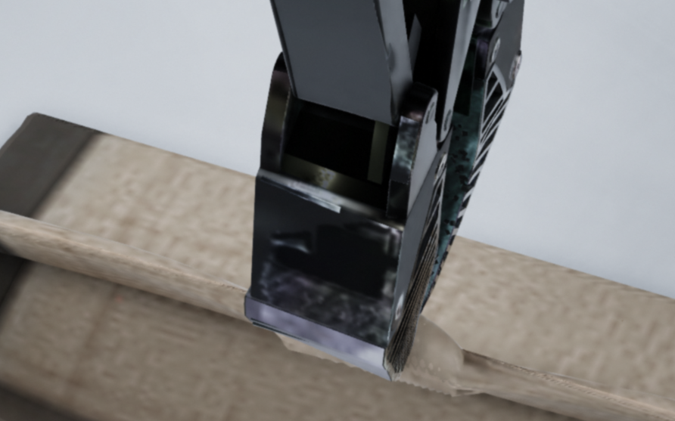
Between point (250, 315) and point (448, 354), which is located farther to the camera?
point (448, 354)

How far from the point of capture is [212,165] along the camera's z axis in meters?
0.63

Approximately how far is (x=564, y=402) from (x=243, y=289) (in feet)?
0.22

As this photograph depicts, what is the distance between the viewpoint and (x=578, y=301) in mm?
603

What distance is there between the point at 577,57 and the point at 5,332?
158 millimetres

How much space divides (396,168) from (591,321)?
0.15m

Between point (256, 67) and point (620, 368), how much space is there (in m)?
0.12

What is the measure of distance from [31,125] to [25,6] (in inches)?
1.88

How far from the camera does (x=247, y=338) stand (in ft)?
1.96

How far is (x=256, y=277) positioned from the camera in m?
0.49

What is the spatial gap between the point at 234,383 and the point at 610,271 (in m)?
0.09

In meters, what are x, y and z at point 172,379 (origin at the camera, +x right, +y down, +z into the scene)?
(-0.035, 0.035, 0.589)

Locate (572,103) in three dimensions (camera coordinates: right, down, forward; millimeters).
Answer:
(55, -25, 655)

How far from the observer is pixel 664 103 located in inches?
25.83

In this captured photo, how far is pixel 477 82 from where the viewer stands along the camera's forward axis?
1.639 feet

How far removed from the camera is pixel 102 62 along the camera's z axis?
0.66m

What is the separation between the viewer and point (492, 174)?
0.64m

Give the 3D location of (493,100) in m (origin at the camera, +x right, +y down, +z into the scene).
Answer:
(0.029, -0.020, 0.516)

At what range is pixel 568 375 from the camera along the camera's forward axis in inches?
22.97

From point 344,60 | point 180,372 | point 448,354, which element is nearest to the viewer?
point 344,60

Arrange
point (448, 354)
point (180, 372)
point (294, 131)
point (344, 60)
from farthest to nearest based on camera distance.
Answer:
point (180, 372) → point (448, 354) → point (294, 131) → point (344, 60)

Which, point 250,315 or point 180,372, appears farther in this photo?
point 180,372
